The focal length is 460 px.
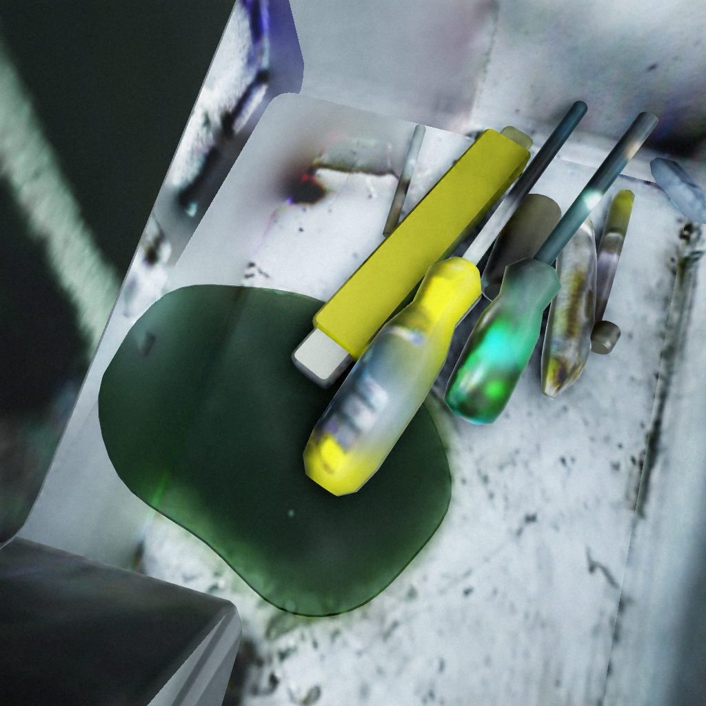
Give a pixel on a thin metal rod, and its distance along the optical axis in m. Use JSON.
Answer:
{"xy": [420, 134], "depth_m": 0.227}

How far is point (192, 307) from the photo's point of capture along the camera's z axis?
0.201 metres

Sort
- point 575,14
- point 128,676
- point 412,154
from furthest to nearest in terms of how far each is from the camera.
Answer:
point 412,154 > point 575,14 > point 128,676

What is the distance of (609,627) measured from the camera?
6.50 inches

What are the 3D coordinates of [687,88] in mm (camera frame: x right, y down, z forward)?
(140, -111, 191)

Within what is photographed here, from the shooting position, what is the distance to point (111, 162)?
0.080 meters

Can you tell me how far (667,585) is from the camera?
0.160 m

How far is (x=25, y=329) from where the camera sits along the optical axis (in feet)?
0.234

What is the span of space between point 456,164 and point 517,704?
217 millimetres

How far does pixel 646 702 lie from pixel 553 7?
10.07 inches

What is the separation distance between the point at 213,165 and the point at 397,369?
141 millimetres

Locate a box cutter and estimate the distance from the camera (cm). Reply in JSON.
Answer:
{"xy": [407, 258], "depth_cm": 19.7}

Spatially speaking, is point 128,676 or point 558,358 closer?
point 128,676

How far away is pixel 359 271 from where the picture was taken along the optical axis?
0.194 meters

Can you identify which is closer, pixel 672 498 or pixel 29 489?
pixel 29 489

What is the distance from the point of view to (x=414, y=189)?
0.223 meters

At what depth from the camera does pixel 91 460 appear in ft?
0.596

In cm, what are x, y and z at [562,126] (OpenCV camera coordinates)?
(9.2, -10.0, 20.1)

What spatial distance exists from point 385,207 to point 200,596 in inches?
7.00

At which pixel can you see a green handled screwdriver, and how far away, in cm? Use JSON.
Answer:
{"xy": [473, 379], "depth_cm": 16.8}

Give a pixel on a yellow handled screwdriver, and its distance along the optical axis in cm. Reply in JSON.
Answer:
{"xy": [414, 349], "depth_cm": 16.6}
